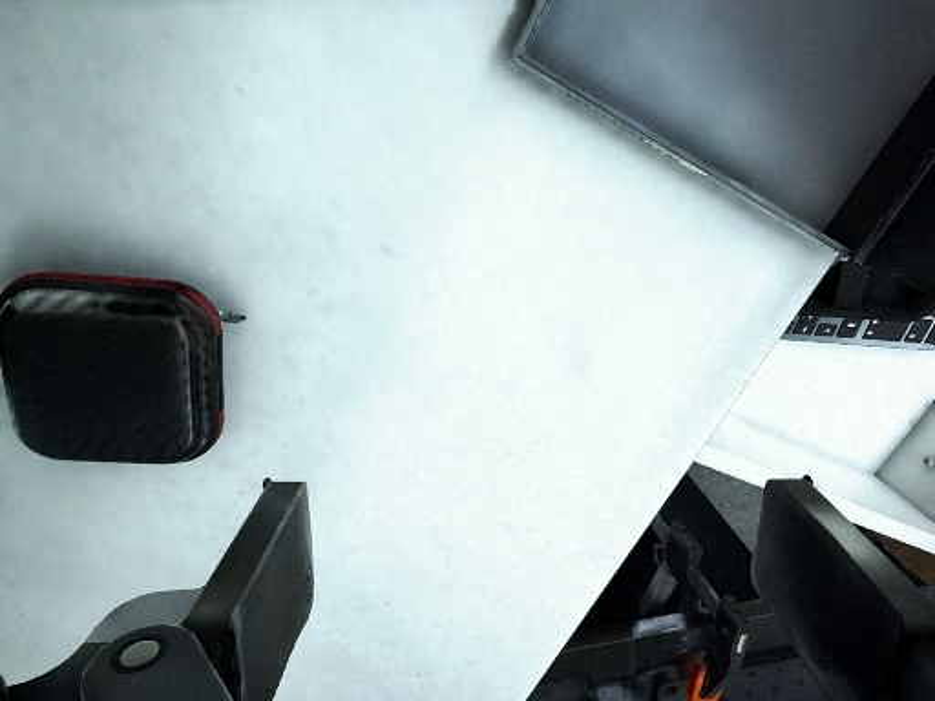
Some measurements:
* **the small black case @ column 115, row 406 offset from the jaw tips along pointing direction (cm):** 9
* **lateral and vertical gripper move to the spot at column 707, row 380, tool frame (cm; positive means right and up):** [+10, -3]
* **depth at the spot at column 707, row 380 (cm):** 29
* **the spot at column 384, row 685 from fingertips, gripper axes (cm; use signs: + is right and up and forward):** [-6, -21, +16]
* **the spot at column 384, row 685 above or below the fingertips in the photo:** below
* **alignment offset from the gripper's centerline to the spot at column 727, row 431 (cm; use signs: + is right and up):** [+17, -12]
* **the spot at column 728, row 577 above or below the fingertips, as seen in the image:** below
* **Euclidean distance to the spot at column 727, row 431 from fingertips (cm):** 36
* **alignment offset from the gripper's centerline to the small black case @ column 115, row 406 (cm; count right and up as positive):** [-14, -2]
